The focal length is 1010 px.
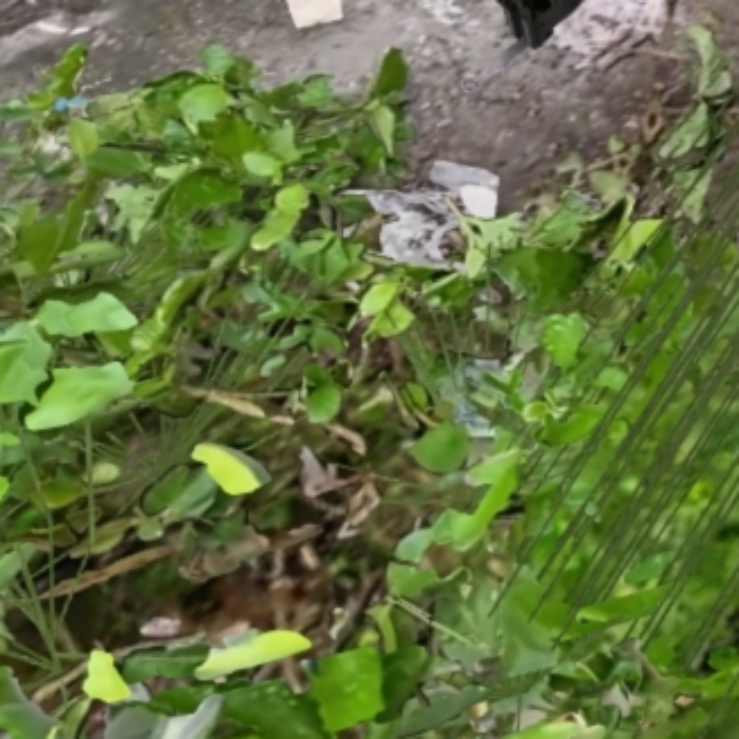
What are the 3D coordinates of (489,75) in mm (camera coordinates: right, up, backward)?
(86, 213, -711)

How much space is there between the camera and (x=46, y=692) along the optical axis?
19.63 inches

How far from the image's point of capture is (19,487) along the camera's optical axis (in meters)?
0.482

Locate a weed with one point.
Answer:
[91,383]

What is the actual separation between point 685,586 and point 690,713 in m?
0.069

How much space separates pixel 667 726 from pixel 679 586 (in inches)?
2.87

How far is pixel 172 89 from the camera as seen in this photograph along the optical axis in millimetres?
661

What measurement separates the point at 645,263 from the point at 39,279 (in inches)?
13.30

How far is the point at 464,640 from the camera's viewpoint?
0.519 meters

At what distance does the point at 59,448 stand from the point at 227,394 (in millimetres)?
103

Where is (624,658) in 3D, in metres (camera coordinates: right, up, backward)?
(0.120, -0.132, -0.478)

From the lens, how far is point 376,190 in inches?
28.14

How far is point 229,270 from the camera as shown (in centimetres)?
57.4

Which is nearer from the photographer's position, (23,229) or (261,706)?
(261,706)

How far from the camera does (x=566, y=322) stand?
1.663ft

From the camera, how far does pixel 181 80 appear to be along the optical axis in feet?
2.173

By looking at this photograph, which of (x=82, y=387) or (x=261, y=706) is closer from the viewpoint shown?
(x=82, y=387)
